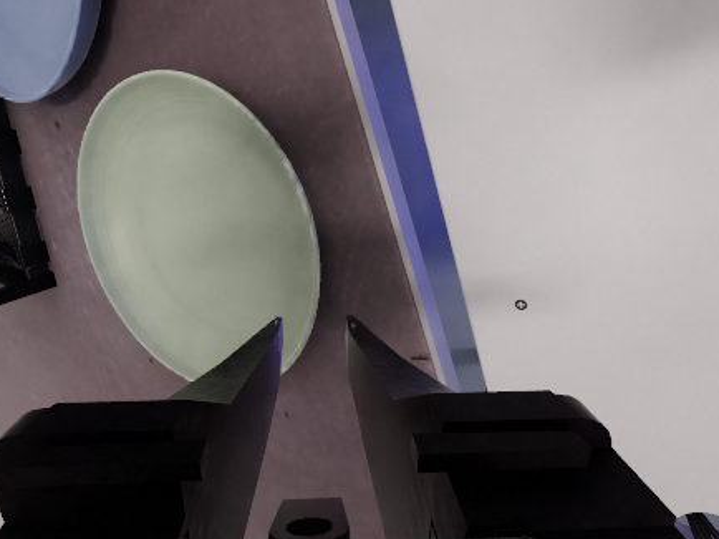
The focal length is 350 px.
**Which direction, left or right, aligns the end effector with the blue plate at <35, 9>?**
Left

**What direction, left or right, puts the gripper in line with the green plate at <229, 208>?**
Left

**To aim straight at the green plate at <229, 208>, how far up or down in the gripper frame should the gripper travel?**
27 mm up

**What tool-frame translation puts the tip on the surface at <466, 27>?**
63 mm to the right; 114 mm up; 39 mm forward

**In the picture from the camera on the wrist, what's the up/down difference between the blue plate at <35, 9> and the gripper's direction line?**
159 mm up

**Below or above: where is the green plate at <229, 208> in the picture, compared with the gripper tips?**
Above

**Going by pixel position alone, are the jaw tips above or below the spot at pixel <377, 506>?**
Above

